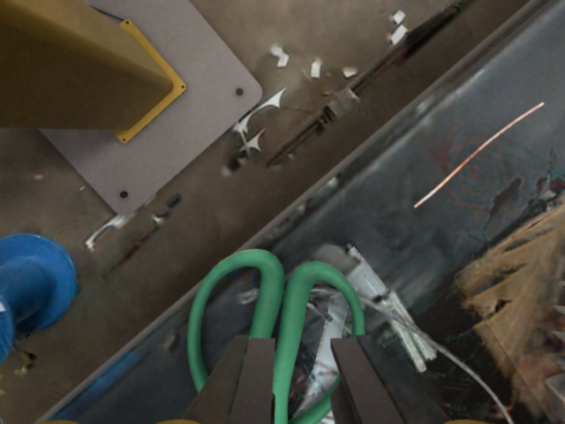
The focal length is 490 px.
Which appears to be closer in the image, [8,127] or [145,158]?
[8,127]

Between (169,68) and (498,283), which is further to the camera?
(169,68)

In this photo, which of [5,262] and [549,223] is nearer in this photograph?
[549,223]

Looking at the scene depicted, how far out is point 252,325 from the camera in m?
0.250

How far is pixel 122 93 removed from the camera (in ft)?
2.731

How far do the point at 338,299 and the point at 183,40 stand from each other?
962 mm

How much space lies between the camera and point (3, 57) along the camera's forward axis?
1.521 ft

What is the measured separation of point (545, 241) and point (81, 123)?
0.742m

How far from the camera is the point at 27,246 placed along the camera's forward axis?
1.171 meters

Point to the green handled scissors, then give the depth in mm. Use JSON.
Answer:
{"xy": [287, 348], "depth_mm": 248}

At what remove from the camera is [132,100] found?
0.918 metres

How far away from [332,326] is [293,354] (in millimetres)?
26

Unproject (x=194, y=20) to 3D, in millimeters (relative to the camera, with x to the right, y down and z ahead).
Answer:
(-193, -420, 1079)

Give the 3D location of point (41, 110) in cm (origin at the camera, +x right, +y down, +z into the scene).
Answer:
(-31.4, -13.1, 63.9)

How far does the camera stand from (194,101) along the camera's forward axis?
3.628 feet

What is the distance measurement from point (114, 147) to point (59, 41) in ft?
2.027

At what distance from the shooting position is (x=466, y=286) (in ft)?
0.843

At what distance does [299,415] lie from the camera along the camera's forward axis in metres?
0.264
